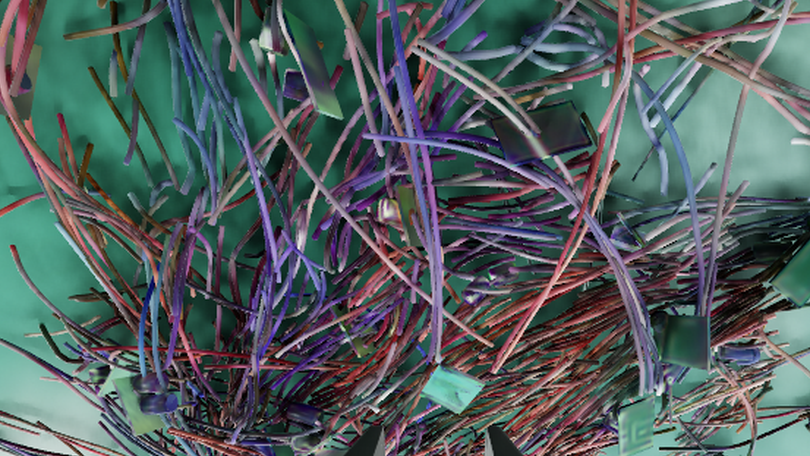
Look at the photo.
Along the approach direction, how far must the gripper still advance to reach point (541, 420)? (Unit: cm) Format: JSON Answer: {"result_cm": 7.7}
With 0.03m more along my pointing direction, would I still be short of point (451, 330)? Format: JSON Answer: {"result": true}
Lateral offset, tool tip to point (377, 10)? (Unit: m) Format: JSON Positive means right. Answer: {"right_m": -0.014}
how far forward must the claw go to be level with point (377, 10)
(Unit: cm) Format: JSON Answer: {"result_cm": 6.2}
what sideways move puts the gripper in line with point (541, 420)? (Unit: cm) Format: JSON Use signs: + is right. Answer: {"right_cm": 4.1}
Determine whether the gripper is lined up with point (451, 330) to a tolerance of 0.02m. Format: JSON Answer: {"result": true}
